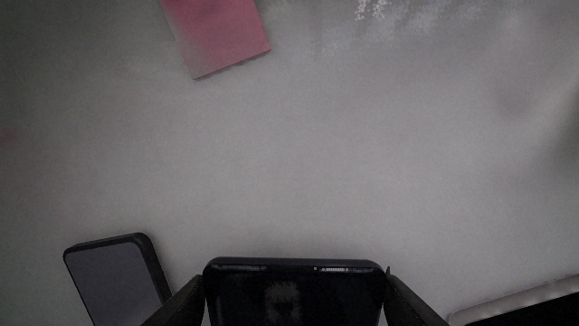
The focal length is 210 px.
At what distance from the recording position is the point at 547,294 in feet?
0.321

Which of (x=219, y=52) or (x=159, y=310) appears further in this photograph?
(x=219, y=52)

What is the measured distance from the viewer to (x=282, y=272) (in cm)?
8.2

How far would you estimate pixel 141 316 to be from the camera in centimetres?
13.7

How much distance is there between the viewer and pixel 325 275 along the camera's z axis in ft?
0.269

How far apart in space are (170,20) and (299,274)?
130 millimetres

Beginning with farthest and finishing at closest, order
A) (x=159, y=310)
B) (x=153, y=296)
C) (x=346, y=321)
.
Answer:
(x=153, y=296)
(x=346, y=321)
(x=159, y=310)

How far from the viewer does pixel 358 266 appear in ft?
0.271

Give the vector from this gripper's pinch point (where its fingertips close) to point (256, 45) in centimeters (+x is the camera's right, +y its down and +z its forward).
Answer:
(-1.8, -10.8, 0.7)

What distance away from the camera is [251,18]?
9.8cm

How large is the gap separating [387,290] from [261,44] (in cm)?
12.1

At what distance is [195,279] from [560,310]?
0.534ft

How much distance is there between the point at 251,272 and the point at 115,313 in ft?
0.420

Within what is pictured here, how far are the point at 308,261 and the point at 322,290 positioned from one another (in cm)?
1.3

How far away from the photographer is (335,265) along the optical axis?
0.083 metres

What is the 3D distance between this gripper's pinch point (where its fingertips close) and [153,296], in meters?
0.099

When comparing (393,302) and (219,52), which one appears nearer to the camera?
(393,302)

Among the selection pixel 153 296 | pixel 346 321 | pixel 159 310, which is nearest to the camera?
pixel 159 310

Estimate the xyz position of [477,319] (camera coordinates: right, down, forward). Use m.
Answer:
(0.092, 0.076, 0.104)

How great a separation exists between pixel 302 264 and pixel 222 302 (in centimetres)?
3.8

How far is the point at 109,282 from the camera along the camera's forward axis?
13.5cm

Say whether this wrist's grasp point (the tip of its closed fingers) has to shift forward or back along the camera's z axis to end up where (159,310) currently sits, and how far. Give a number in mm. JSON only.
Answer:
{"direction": "back", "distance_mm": 23}

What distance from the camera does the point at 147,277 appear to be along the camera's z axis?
0.425 feet

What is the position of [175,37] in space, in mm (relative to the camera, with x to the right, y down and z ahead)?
(-56, -62, 105)

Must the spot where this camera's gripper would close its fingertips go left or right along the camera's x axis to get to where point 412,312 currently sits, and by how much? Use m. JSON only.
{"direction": "right", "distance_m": 0.038}

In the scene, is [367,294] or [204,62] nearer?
[367,294]

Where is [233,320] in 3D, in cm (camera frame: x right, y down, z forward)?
(-2.4, 6.8, 9.2)
